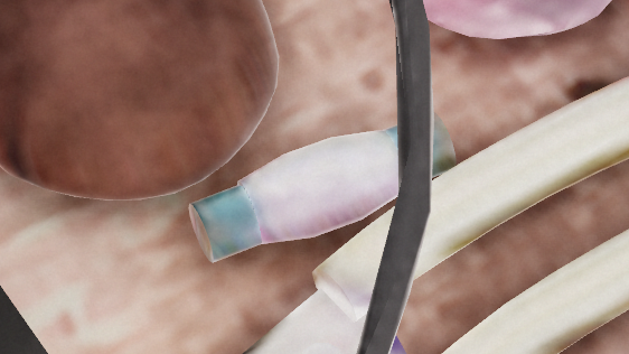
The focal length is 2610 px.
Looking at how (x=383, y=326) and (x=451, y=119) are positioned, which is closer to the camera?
(x=383, y=326)

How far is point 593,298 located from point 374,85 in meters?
0.076

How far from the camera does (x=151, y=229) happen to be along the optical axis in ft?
1.854

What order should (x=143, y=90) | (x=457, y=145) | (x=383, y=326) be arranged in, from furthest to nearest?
(x=457, y=145) → (x=143, y=90) → (x=383, y=326)

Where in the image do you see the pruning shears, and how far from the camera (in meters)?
(625, 133), 0.562 meters

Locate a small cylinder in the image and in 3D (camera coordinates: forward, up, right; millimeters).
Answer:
[324, 186], at (549, -2, 2)

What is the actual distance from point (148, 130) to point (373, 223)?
52 mm

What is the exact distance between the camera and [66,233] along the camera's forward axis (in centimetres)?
56.3

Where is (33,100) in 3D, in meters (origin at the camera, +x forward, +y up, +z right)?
(0.543, 0.016, -0.059)

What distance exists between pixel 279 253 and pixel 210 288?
0.017 metres

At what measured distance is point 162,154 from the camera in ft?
1.786

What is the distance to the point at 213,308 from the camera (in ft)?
1.823

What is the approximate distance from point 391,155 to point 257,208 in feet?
0.102

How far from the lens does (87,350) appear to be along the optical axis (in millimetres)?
550

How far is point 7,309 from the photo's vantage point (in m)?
0.442

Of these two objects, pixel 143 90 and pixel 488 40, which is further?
pixel 488 40

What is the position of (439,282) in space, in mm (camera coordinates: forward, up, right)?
(560, -23, 27)

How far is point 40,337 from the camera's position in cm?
55.1

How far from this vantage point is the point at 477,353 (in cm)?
53.5
